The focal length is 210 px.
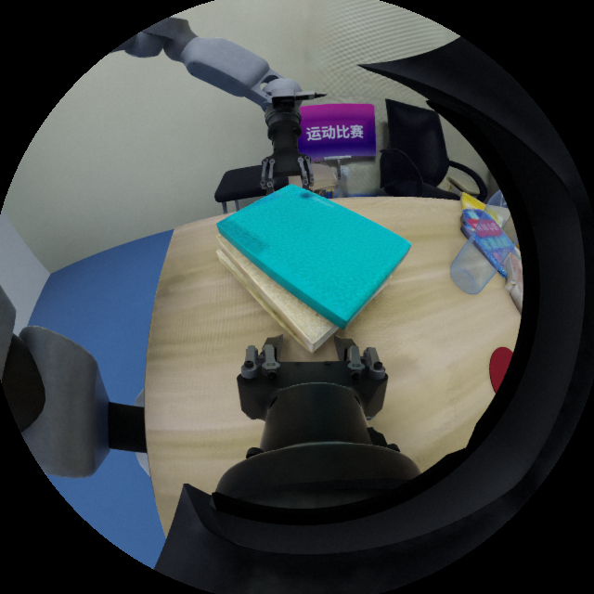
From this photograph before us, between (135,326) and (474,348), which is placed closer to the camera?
(474,348)

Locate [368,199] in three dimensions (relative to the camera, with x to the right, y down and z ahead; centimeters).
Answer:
(16.5, -22.4, 43.2)

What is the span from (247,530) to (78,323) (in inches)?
81.31

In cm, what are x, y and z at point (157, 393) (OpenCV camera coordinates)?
(-17.1, 11.8, 20.3)

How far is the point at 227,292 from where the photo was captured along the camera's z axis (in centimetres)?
28.7

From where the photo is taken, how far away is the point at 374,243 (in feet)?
0.68

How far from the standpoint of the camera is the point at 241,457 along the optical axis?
6.63 inches

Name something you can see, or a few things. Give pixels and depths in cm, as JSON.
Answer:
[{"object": "black office chair", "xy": [413, 153], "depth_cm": 101.6}, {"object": "translucent plastic bottle", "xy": [493, 235], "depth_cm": 19.1}, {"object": "turquoise book", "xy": [317, 255], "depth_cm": 19.9}]

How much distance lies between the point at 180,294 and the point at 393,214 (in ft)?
1.41

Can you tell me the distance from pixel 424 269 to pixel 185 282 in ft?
1.27

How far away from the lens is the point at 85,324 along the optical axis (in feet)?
3.46

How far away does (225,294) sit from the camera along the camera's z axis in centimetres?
28.5

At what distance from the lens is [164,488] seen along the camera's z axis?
134 mm

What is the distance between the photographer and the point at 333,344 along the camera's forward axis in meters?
0.24

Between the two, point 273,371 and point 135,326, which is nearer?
point 273,371

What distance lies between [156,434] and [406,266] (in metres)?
0.42

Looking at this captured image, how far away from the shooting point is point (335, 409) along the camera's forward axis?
7.2 centimetres

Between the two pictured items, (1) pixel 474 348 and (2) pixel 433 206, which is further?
(2) pixel 433 206
